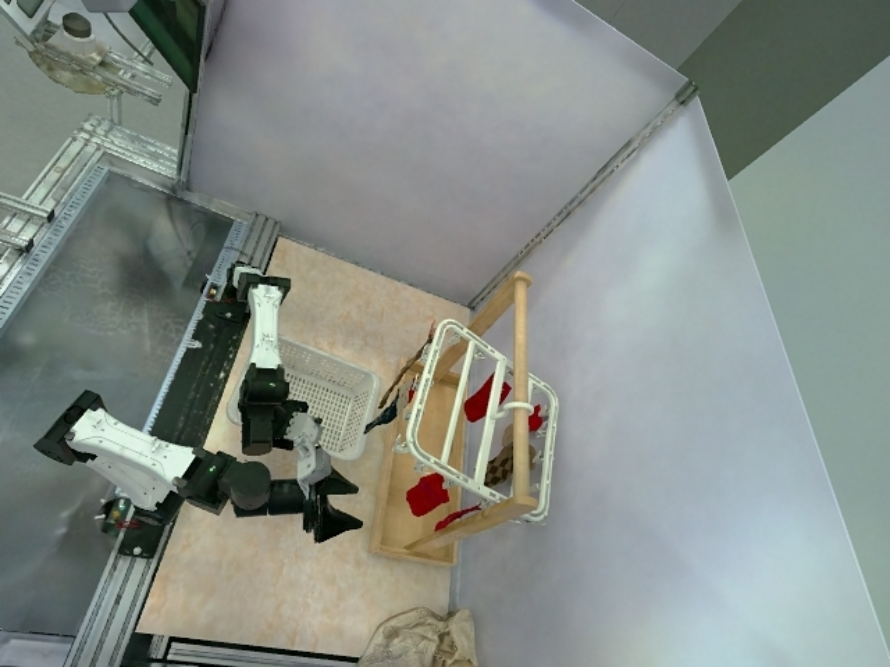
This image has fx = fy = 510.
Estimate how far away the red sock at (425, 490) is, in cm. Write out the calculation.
Real size ≈ 7.6 cm
Edge pixels: (420, 477), (433, 508)
Apparent size = √((433 − 420)² + (508 − 477)²) = 34 px
Depth = focal length × real size ÷ apparent size = 510 × 7.6 ÷ 34 = 114.0 cm
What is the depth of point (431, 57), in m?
1.186
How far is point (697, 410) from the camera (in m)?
0.891
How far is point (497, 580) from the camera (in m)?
1.252
